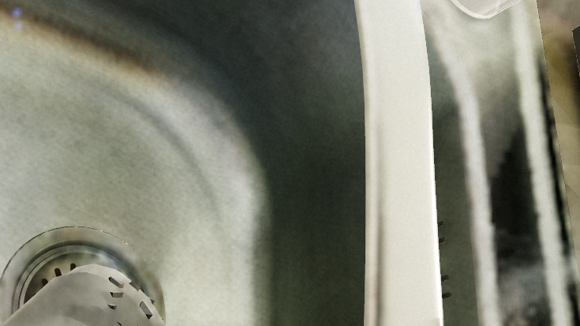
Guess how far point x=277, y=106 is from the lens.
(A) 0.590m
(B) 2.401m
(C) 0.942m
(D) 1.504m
(A)

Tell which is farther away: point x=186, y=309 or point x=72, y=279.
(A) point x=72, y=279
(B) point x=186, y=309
(B)

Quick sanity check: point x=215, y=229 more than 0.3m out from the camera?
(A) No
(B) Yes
(B)

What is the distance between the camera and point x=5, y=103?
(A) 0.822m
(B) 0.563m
(B)

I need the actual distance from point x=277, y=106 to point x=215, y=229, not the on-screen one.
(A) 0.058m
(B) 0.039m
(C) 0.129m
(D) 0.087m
(D)

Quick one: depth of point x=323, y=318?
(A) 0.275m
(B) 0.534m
(B)

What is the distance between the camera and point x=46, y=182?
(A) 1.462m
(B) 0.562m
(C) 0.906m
(B)

